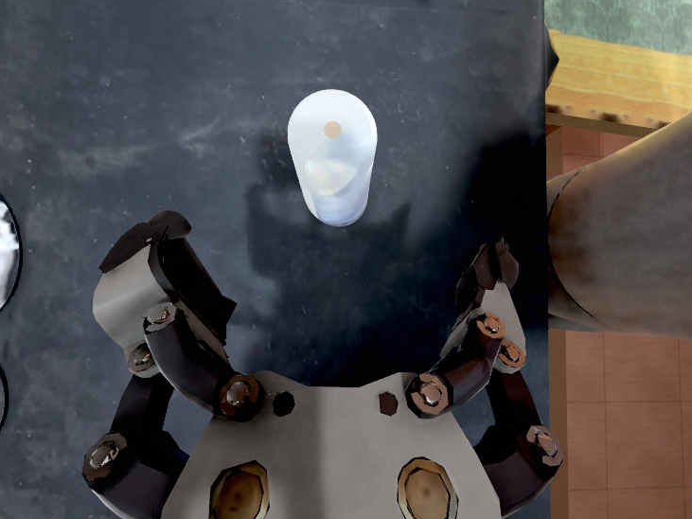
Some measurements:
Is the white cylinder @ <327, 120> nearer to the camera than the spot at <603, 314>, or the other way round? The white cylinder @ <327, 120>
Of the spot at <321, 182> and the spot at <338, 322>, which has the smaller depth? The spot at <321, 182>
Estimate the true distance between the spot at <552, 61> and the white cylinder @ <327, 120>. 10.8 inches
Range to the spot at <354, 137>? 6.5 inches
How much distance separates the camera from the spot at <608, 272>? 9.7 inches
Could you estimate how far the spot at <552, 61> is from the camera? 10.5 inches
